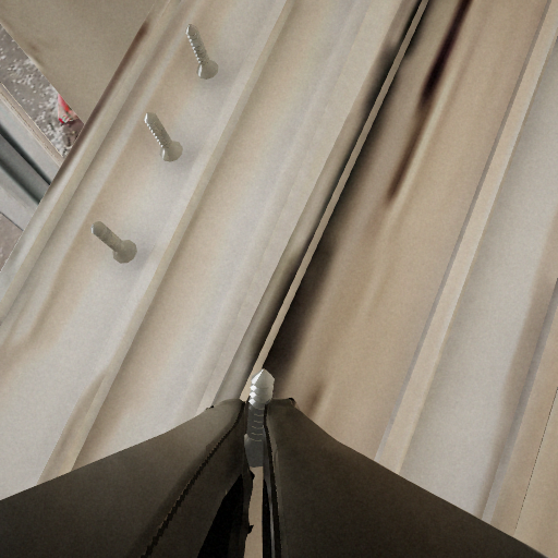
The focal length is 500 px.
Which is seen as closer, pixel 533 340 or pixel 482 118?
pixel 533 340

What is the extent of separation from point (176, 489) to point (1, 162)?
24.2cm

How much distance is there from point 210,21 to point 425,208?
4.13 inches

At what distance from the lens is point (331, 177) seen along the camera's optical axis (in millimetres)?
145

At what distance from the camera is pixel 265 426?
0.223 ft

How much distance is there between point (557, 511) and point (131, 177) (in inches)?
6.01

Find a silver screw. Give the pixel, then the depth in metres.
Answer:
(167, 147), 0.154 metres

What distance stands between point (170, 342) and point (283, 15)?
0.117 metres

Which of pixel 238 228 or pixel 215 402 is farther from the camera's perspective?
pixel 238 228

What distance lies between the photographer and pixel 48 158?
9.29 inches

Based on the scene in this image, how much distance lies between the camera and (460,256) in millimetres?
131

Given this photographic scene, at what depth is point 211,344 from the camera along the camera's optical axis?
136 millimetres

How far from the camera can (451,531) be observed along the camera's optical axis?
3.2 cm

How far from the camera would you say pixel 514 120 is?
14.1 cm

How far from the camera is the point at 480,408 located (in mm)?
121

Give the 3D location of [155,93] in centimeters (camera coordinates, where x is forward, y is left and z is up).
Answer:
(17.3, 4.2, 6.4)

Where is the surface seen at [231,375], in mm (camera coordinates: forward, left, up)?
(130, 12, -25)

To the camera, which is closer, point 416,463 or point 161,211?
point 416,463
